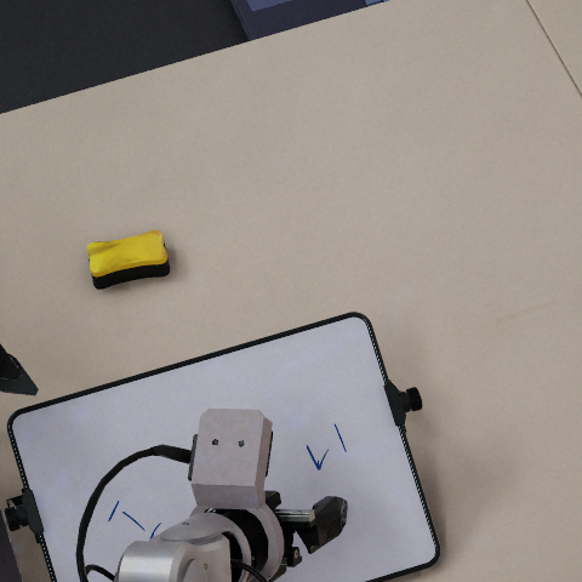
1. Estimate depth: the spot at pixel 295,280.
2.34 meters
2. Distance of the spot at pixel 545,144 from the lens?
2.41 meters
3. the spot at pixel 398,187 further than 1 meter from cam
Yes
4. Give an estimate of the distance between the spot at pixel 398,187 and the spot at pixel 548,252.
0.15 meters
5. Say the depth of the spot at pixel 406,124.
2.45 meters
